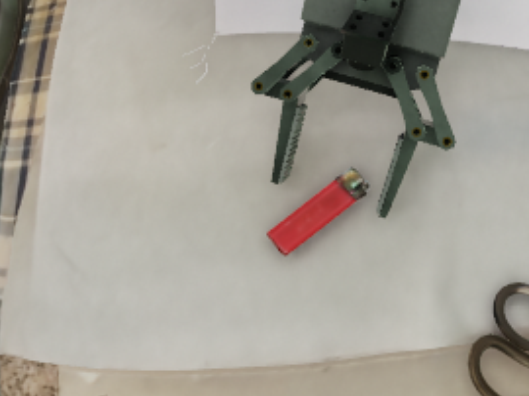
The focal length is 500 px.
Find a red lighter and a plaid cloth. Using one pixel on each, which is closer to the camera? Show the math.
Red lighter: at (353, 193), depth ~ 35.6 cm
Plaid cloth: at (10, 179), depth ~ 39.5 cm
Compare the depths: 35.6 < 39.5
Answer: red lighter
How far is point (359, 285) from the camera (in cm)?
34.1
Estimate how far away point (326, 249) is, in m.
0.352
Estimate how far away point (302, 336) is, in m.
0.330
